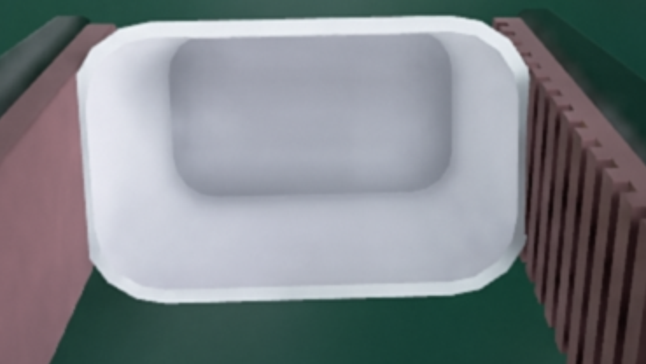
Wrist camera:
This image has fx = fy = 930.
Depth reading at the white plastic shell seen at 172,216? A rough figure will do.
approximately 12 cm
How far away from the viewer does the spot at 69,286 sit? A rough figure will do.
approximately 8 cm
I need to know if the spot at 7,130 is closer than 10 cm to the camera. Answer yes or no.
yes
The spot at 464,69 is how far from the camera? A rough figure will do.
approximately 12 cm
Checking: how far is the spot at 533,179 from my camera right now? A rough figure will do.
approximately 9 cm
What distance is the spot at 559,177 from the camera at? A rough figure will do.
approximately 8 cm
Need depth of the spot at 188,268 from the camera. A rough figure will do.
approximately 10 cm
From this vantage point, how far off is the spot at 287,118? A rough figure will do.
approximately 13 cm
